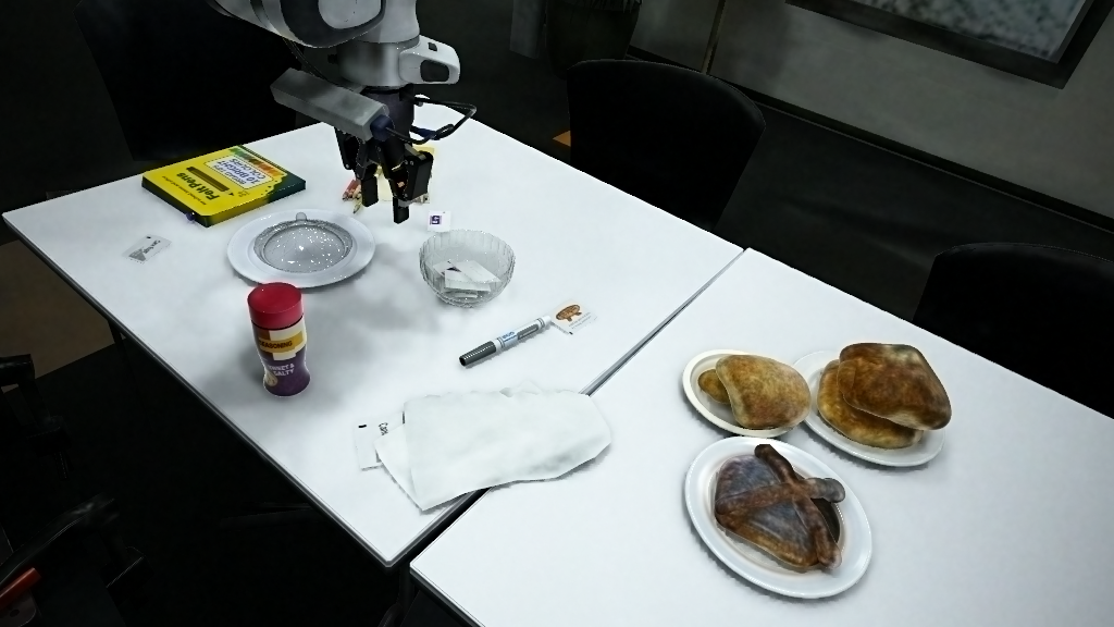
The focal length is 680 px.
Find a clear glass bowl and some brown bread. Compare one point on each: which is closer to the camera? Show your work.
Clear glass bowl: pixel (478, 293), depth: about 85.5 cm
Brown bread: pixel (914, 393), depth: about 74.5 cm
Comparison: 74.5 < 85.5
Closer to the camera: brown bread
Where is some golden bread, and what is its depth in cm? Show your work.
Position in the image: (766, 385)
Edge pixels: (727, 393), (809, 388)
Apparent size = sqrt((809 - 727)^2 + (393 - 388)^2) = 82 px
True size: about 9.2 cm
Distance from the camera = focal length * true size / apparent size = 680 * 9.2 / 82 = 76.3 cm
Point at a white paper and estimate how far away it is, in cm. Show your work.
Position in the image: (475, 430)
Edge pixels: (383, 463), (598, 409)
Apparent size = sqrt((598 - 383)^2 + (463 - 409)^2) = 222 px
True size: about 24.2 cm
Distance from the camera = focal length * true size / apparent size = 680 * 24.2 / 222 = 74.1 cm
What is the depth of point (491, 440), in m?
0.72
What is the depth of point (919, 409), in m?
0.74
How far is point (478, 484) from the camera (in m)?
0.66
